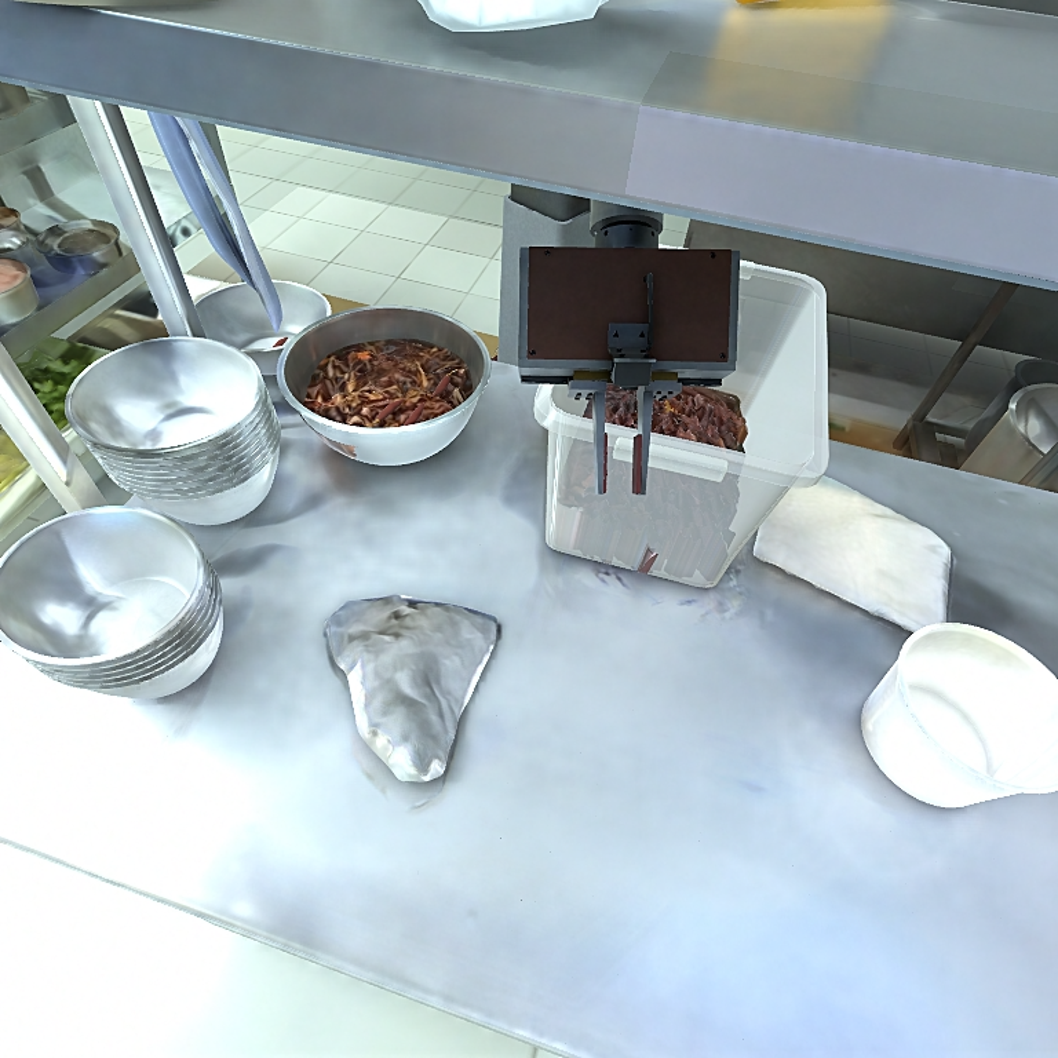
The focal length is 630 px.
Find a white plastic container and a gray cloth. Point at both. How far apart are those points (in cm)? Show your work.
White plastic container: pixel (958, 732), depth ≈ 57.9 cm
Gray cloth: pixel (423, 652), depth ≈ 56.4 cm
Gap across the image ≈ 49.3 cm
Depth gap = 57.9 - 56.4 = 1.5 cm
Straight-line distance = √(gap across the image² + depth gap²) = √(49.3² + 1.5²) = 49.3 cm
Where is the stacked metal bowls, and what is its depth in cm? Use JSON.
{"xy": [69, 599], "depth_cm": 52.6}
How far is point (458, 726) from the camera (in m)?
0.552
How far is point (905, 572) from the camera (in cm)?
67.5
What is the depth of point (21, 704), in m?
0.538
